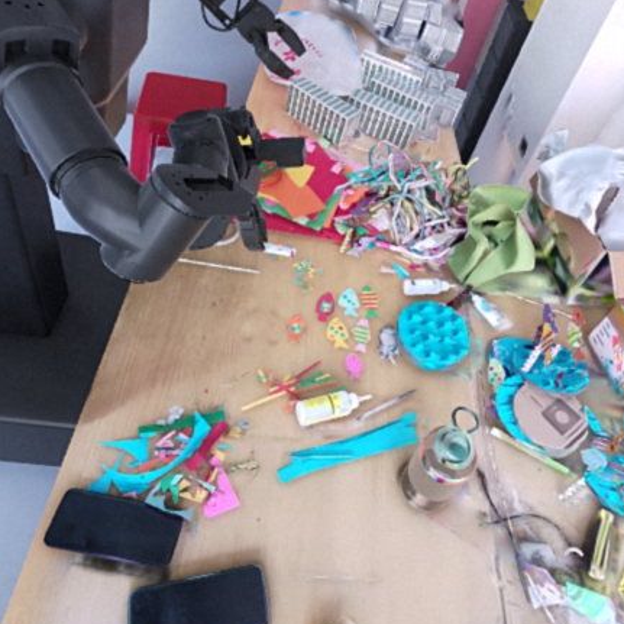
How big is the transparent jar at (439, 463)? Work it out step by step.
Real span ≈ 16.4 cm
Endpoints: (408, 500), (479, 420)
Apparent span = sqrt((479 - 408)^2 + (500 - 420)^2) = 107 px
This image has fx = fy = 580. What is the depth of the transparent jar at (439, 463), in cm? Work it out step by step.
Distance = focal length * real span / apparent span = 580 * 16.4 / 107 = 88.9 cm
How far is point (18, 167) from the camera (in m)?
1.01
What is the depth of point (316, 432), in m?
0.95
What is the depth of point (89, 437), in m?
0.86
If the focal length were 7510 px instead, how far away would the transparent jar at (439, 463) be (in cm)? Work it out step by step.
Distance = focal length * real span / apparent span = 7510 * 16.4 / 107 = 1151.1 cm
